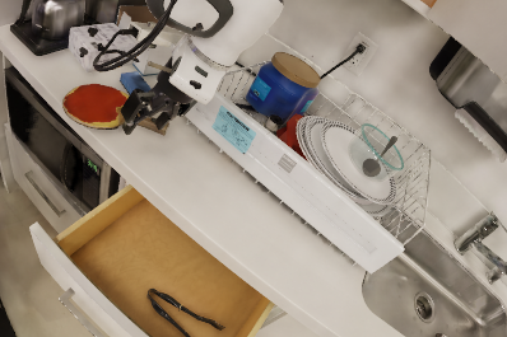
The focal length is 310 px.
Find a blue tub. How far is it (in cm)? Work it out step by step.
Location: (264, 87)
Opposite edges: (253, 80), (306, 110)
Size in the image = √((306 - 253)² + (110 - 80)²) = 61 px
True size ≈ 17.6 cm
Depth = focal length · true size / size in the image = 310 · 17.6 / 61 = 89.4 cm
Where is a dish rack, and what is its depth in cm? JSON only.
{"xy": [324, 195], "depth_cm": 56.2}
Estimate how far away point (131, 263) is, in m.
0.613
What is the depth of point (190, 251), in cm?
69.0
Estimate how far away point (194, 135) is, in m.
0.710
